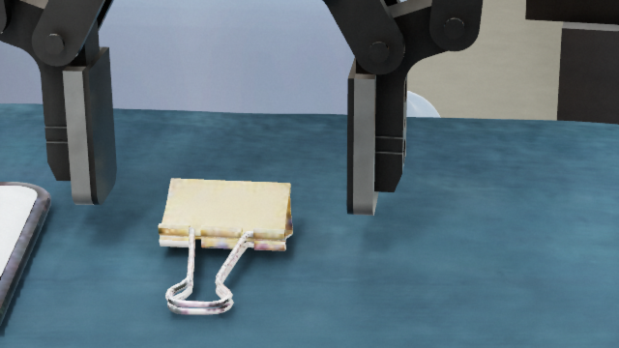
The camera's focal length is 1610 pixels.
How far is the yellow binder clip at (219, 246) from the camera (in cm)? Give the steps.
True size ≈ 3.2 cm
Endpoints: (160, 246), (285, 246)
Size in the image = 285 - 160 = 125 px
Depth = focal length * true size / size in the image = 1610 * 3.2 / 125 = 41.2 cm
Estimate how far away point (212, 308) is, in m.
0.38
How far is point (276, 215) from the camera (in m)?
0.41
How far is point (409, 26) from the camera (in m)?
0.39
